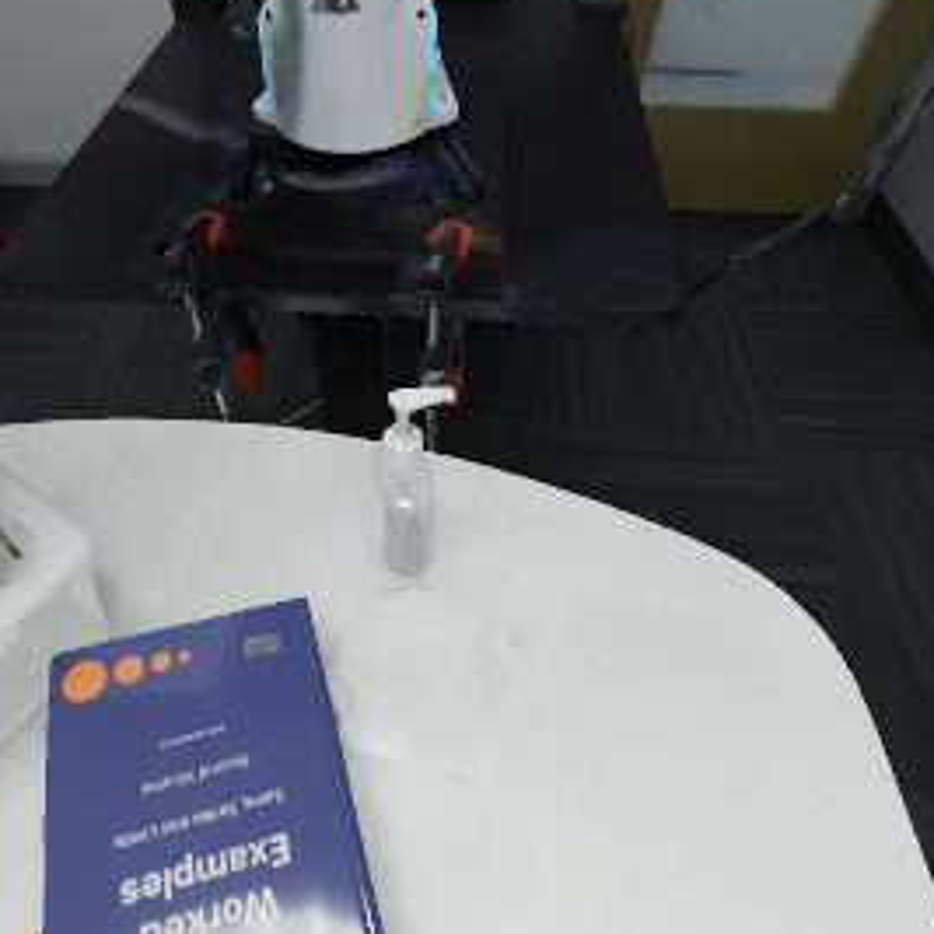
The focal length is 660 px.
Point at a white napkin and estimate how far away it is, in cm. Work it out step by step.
Position in the image: (421, 704)
Edges: (383, 755), (447, 596)
Size in pixels = √((447 - 383)² + (755 - 596)²) = 171 px
True size ≈ 13.1 cm
Depth = focal length · true size / size in pixels = 660 · 13.1 / 171 = 50.6 cm
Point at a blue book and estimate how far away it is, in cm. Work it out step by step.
Position in the image: (148, 841)
Edges: (42, 876), (356, 804)
Size in pixels = √((356 - 42)² + (876 - 804)²) = 322 px
True size ≈ 18.5 cm
Depth = focal length · true size / size in pixels = 660 · 18.5 / 322 = 37.9 cm
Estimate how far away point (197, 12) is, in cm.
88.7
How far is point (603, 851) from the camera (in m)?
0.425
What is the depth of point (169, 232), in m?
0.576
